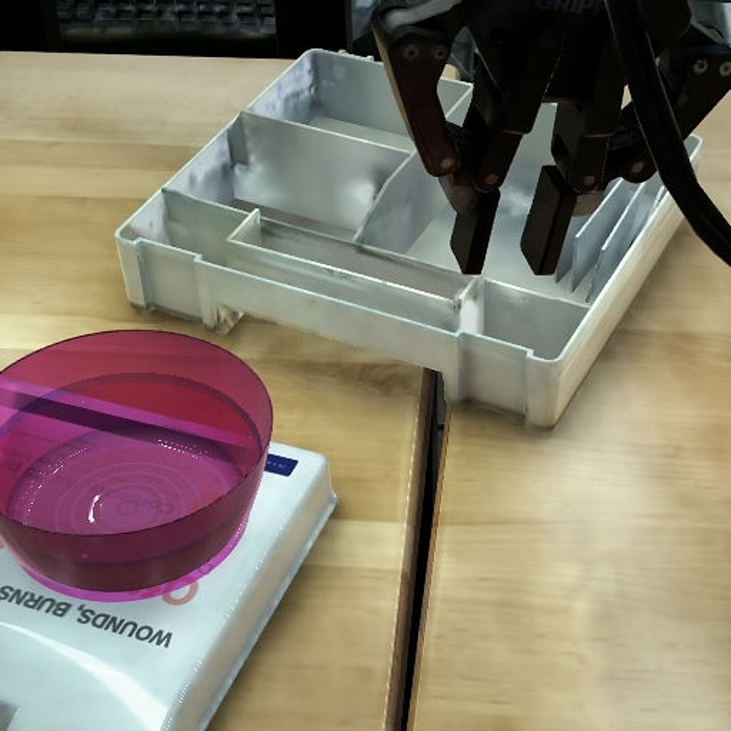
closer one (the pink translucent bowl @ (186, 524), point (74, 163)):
pink translucent bowl @ (186, 524)
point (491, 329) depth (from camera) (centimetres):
78.8
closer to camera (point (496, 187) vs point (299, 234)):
point (496, 187)
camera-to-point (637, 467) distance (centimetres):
73.6
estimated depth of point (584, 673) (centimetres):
64.8
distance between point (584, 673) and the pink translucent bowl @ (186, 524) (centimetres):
16.1
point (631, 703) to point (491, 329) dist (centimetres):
21.1
